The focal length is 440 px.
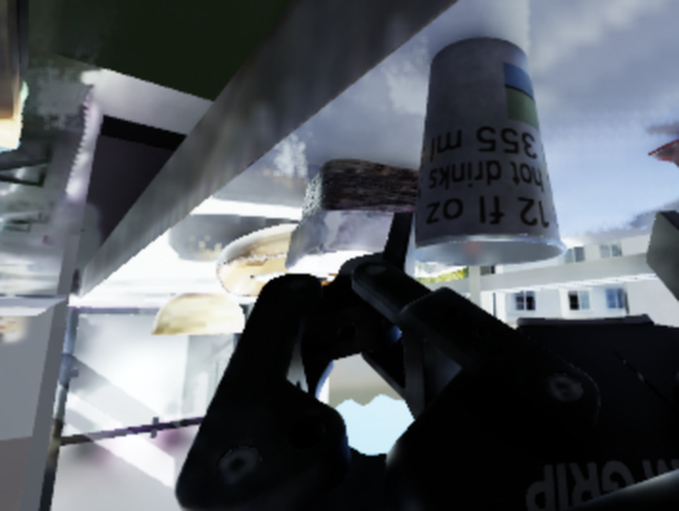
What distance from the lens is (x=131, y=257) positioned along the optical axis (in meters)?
1.024

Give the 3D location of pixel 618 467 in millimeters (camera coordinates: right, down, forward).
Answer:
(42, 32, 58)

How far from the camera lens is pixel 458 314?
85 mm

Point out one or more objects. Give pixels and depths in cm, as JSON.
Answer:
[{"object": "coffee cup", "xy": [492, 98], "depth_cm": 20.5}]

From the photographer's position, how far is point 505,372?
0.229ft

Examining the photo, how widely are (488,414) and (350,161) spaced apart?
349mm

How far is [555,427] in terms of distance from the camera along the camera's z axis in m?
0.062

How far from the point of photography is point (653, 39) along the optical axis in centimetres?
19.5

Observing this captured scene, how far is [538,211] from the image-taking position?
0.192 m

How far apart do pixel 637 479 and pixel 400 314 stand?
52mm

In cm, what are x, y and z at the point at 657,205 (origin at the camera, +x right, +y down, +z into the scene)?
(42.9, -6.6, 48.5)

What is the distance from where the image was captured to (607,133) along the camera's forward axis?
305 mm

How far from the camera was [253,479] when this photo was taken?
69 mm

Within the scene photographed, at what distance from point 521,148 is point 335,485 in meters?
0.180

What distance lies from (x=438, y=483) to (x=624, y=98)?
11.83 inches
